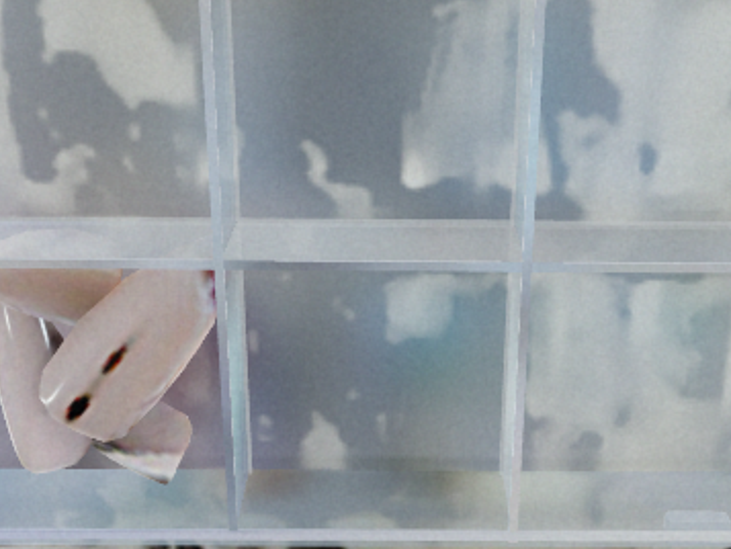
Input: How far is the spot at column 185, row 285 from me, looking through this camera?
[a] 13.9 cm
[b] 9.9 cm
Output: [a]
Input: is the spot at column 631, row 263 more distant from the lens than the spot at column 31, row 453
[a] Yes
[b] No
Output: [b]
Input: Which one is more distant from the lens: the spot at column 170, row 455 or the spot at column 410, row 263?
[a] the spot at column 170, row 455
[b] the spot at column 410, row 263
Output: [a]
Input: Tell me how far into the scene the spot at column 527, row 537 sits, measured from the camera.
[a] 13.6 cm
[b] 4.4 cm
[c] 9.4 cm
[d] 6.4 cm
Output: [a]
